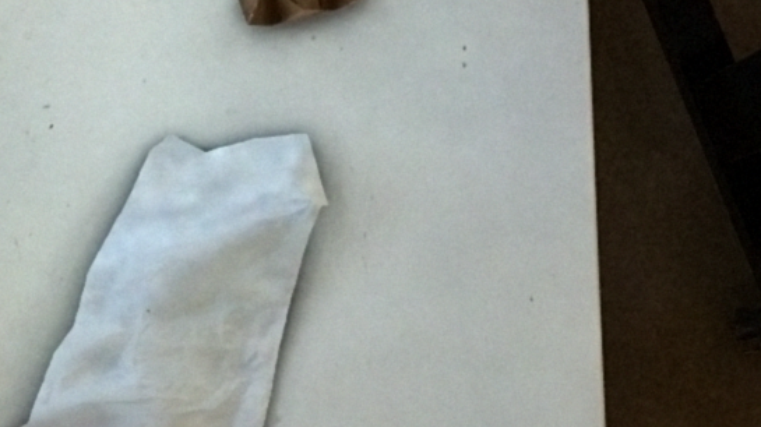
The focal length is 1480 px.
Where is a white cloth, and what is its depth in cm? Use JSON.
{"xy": [123, 370], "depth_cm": 73.0}
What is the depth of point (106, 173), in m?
0.769
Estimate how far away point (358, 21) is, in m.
0.812
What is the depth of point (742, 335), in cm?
190.0
